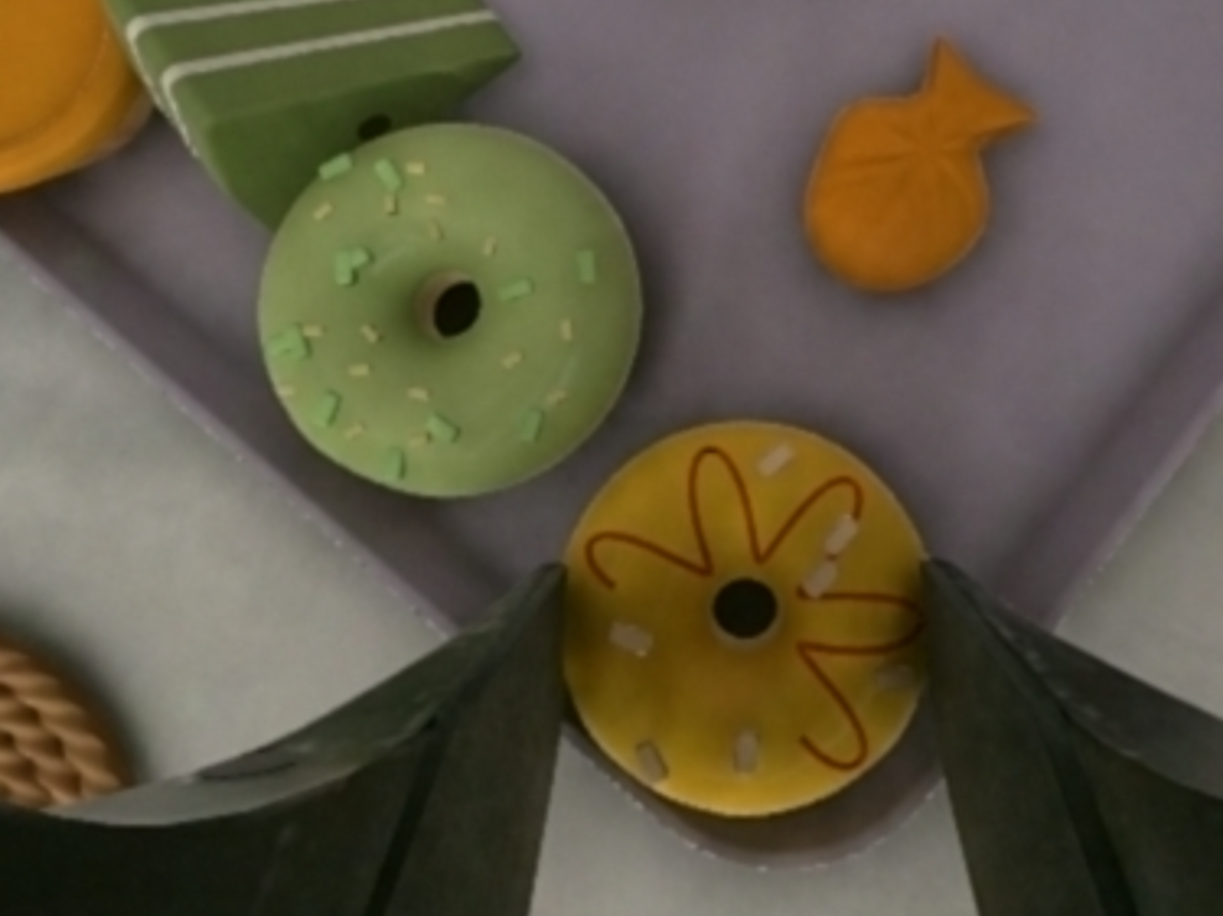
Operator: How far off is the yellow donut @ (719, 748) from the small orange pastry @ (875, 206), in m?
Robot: 0.098 meters.
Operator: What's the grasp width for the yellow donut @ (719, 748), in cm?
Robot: 6.1 centimeters.
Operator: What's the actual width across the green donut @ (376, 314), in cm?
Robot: 6.6 centimeters.
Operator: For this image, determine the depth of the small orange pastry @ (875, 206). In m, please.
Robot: 0.148 meters.
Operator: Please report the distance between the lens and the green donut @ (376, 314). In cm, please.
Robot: 13.8 centimeters.
